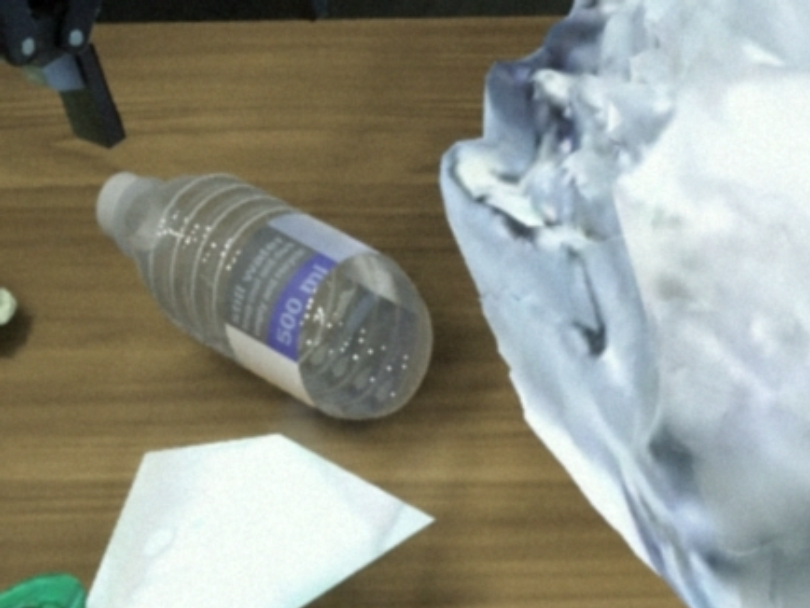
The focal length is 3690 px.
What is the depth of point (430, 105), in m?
1.432
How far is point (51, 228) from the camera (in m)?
1.396
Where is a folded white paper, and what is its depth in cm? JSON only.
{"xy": [198, 545], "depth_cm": 116.9}
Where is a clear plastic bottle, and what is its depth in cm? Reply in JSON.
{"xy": [277, 323], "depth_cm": 125.4}
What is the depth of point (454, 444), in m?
1.277
